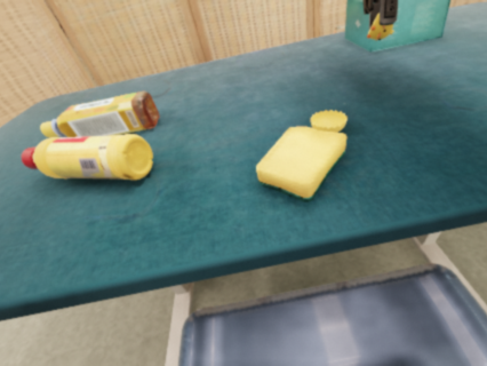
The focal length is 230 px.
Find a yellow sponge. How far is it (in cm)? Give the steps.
Location: (311, 151)
Edge pixels: (277, 141), (327, 177)
Apparent size = √((327 - 277)² + (177 - 141)²) = 62 px
True size ≈ 7.5 cm
Depth = focal length · true size / apparent size = 230 · 7.5 / 62 = 27.8 cm
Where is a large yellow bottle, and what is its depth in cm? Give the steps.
Location: (109, 161)
Edge pixels: (33, 156), (152, 156)
Apparent size = 152 - 33 = 119 px
True size ≈ 15.6 cm
Depth = focal length · true size / apparent size = 230 · 15.6 / 119 = 30.2 cm
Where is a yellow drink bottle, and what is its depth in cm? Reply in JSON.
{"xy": [96, 116], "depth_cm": 40.0}
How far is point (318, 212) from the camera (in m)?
0.228
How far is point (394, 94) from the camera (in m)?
0.377
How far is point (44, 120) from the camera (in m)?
0.569
